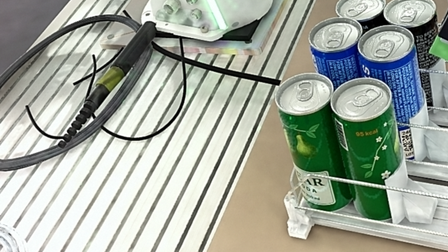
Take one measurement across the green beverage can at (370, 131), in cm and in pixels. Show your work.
Actual span ≈ 5.1 cm
Edges: (338, 138), (397, 126)
Span in the image = √((397 - 338)² + (138 - 126)²) = 60 px
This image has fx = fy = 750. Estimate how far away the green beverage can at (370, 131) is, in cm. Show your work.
Depth = focal length × actual span / span in the image = 750 × 5.1 / 60 = 63.7 cm
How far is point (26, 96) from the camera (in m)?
1.194
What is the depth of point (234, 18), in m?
1.191
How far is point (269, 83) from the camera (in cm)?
109.0
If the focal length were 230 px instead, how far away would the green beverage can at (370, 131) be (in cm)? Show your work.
Depth = focal length × actual span / span in the image = 230 × 5.1 / 60 = 19.6 cm
